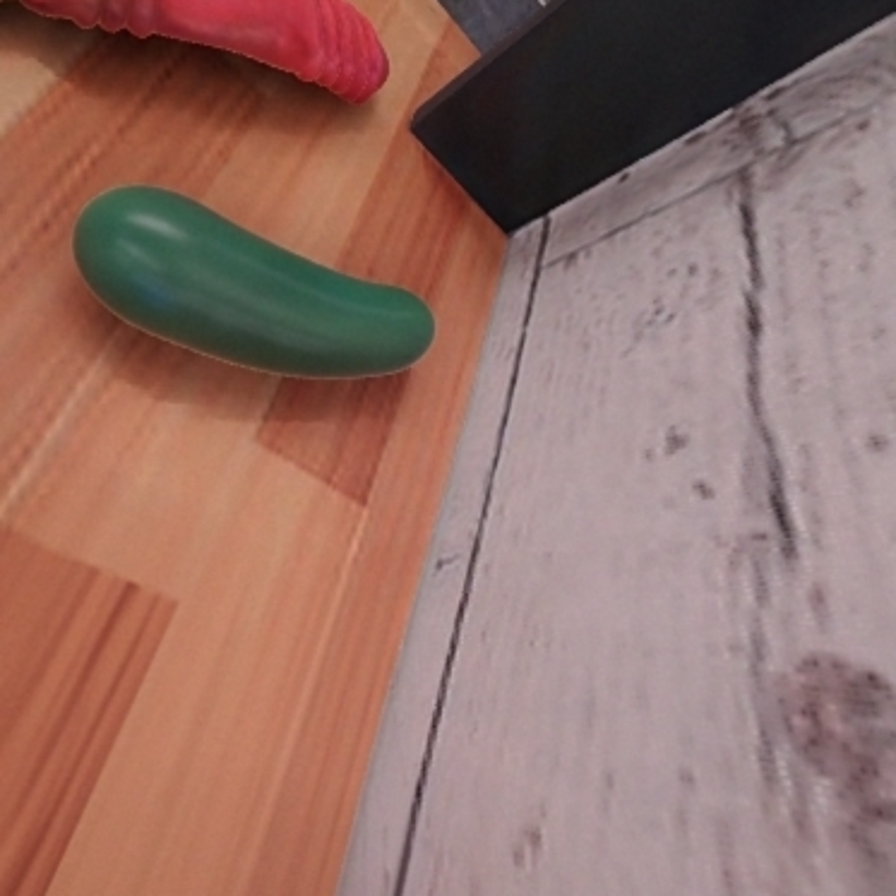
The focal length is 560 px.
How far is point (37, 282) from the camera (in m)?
0.089
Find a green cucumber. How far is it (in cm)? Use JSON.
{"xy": [315, 327], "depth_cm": 9.6}
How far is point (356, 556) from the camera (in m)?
0.116
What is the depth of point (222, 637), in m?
0.095
